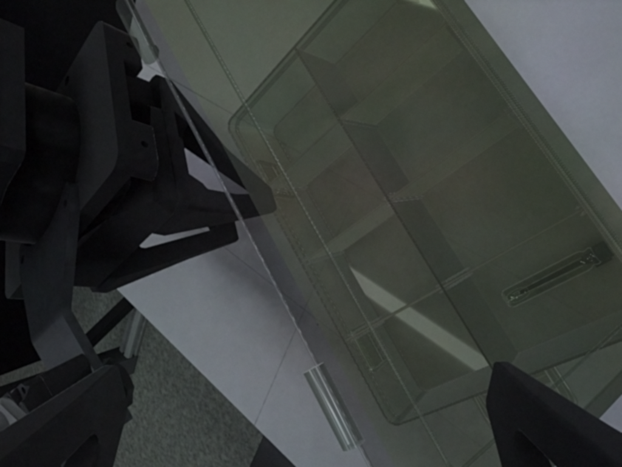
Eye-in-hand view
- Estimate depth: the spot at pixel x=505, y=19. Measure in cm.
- 22 cm.
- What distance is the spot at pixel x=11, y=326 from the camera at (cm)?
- 133 cm.
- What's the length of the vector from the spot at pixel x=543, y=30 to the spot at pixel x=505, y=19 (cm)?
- 2 cm.
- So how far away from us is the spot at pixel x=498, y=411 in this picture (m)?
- 0.10 m.
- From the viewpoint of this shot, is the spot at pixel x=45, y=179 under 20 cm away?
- Yes.
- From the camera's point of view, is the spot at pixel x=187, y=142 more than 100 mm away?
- Yes.
